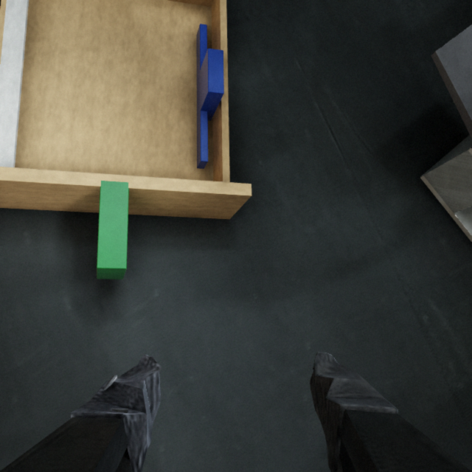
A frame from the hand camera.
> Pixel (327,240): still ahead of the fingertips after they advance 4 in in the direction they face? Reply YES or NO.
YES.
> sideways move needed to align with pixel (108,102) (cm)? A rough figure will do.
Left 7 cm.
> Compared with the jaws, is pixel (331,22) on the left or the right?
Right.
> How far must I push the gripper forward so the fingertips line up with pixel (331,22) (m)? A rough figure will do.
Around 0.24 m.
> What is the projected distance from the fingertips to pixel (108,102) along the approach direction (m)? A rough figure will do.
Around 0.16 m.
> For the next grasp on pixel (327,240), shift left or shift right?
Right.
